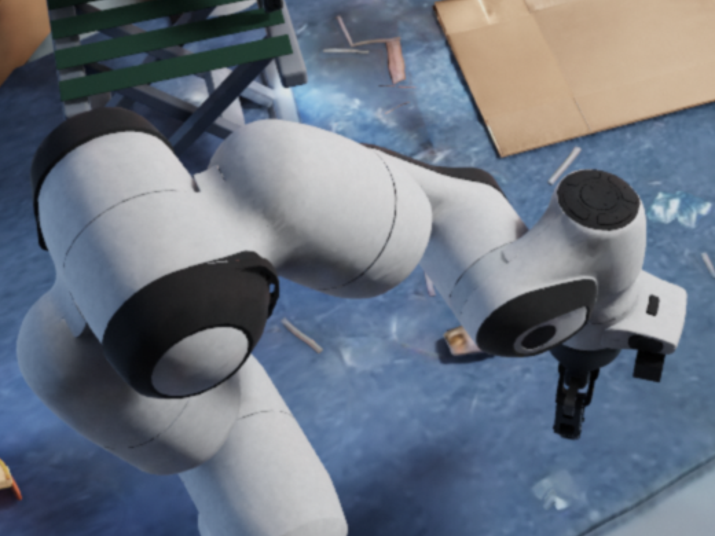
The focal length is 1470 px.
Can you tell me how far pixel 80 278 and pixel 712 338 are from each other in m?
0.957

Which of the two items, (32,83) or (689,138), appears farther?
(32,83)

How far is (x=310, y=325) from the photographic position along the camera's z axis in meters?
1.750

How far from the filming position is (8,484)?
1.588 m

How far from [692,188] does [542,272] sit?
675mm

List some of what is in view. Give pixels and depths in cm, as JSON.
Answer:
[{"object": "low stool", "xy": [66, 8], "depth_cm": 170.2}, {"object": "translucent scrap", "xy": [682, 205], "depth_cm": 181.5}, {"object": "flat cardboard sheet", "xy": [660, 25], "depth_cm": 198.0}]

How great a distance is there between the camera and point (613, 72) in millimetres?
1936

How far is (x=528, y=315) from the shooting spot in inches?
48.01

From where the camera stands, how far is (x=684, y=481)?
63.50 inches

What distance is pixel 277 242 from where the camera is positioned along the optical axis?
97.7cm

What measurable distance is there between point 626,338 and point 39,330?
559 mm

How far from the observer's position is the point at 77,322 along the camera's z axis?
99.9 cm

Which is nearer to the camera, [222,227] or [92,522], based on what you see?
[222,227]

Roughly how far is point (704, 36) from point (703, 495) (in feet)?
2.188

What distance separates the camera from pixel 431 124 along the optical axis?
1909mm

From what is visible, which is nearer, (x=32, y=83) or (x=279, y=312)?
(x=279, y=312)

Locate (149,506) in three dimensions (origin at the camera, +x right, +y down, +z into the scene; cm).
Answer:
(-23.1, 26.4, 162.5)

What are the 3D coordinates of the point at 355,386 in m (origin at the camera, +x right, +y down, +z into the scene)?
(-0.002, 0.137, 1.697)
